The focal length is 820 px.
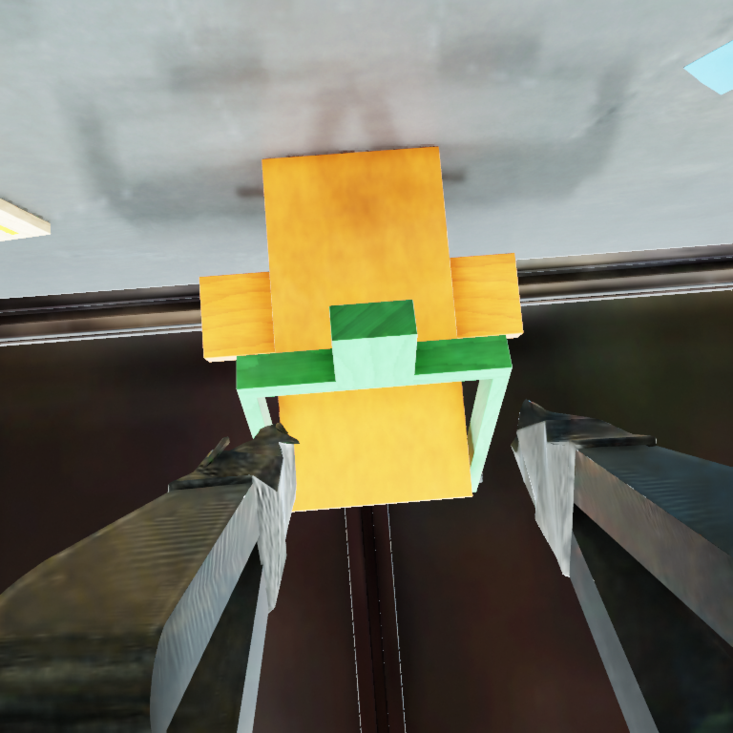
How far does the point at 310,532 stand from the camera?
39.8cm

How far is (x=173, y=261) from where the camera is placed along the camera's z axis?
344 millimetres

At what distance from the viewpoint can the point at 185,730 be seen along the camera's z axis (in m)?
0.107

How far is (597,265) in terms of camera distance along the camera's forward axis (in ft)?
1.294

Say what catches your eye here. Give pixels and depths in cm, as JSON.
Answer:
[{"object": "orange open box", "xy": [389, 362], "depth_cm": 18.1}]

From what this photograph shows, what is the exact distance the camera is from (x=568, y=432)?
0.424 feet

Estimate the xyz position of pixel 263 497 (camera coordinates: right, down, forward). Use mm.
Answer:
(-15, 20, 123)

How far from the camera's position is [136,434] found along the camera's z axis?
1.320ft

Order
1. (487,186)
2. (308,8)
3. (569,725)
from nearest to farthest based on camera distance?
(308,8) → (487,186) → (569,725)

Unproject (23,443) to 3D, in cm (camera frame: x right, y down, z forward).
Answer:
(-16.7, 3.7, 40.1)

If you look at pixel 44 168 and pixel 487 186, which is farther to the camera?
pixel 487 186

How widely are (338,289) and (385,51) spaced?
2.81 inches

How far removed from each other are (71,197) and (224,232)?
6.4 centimetres

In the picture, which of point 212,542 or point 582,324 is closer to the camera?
point 212,542

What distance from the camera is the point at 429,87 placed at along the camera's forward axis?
0.204 m

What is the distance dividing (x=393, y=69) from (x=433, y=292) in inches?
2.59

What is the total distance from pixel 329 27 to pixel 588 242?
0.227 meters

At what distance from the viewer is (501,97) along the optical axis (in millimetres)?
213
